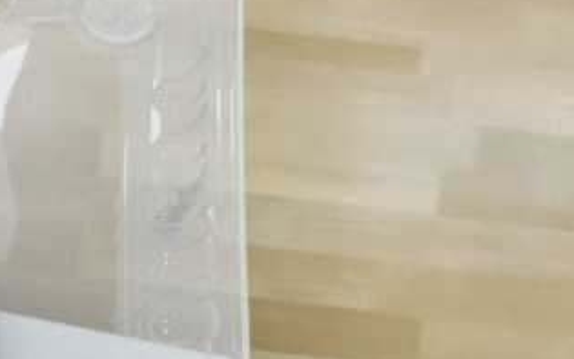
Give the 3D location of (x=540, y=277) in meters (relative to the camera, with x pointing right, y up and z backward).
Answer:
(0.127, -0.053, -0.390)

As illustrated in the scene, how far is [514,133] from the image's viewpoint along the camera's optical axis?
0.409m

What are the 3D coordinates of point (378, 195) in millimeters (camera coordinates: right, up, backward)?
(45, -10, -384)

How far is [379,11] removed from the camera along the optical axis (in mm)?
413

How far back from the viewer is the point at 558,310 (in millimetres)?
387

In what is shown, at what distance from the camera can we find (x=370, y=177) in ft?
1.268

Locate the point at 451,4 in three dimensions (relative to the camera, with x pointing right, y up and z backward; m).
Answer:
(0.084, 0.092, -0.422)

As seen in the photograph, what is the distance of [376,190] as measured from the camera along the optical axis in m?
0.385

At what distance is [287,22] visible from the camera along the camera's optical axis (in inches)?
15.78

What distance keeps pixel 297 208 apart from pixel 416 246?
6.4 cm

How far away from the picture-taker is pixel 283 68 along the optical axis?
1.290 ft

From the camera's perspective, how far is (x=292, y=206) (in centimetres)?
37.3

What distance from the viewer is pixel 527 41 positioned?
0.425m
